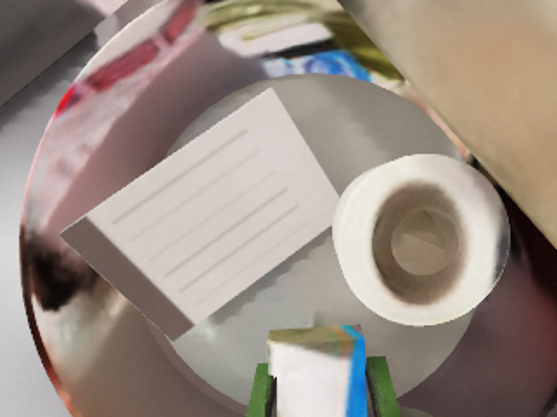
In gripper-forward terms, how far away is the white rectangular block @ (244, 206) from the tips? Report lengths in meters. 0.025
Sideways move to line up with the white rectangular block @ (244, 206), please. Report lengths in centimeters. left 3.0
